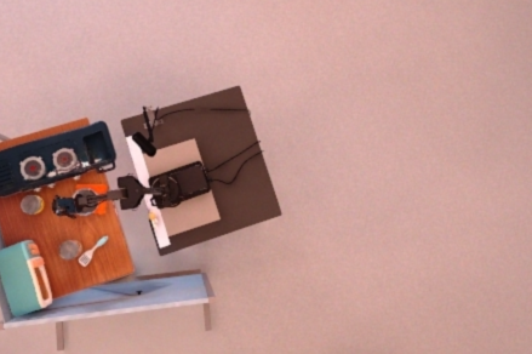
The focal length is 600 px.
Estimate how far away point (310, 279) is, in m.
2.998
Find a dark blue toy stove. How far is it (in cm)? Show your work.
Pixel: (15, 176)
Edge pixels: (42, 138), (55, 182)
Size in pixels = √((55 − 42)² + (182 − 138)²) = 46 px
Actual size ≈ 16.7 cm
Distance = focal length × actual size / size in pixels = 600 × 16.7 / 46 = 217.8 cm
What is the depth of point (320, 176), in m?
3.076
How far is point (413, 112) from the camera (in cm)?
320.2
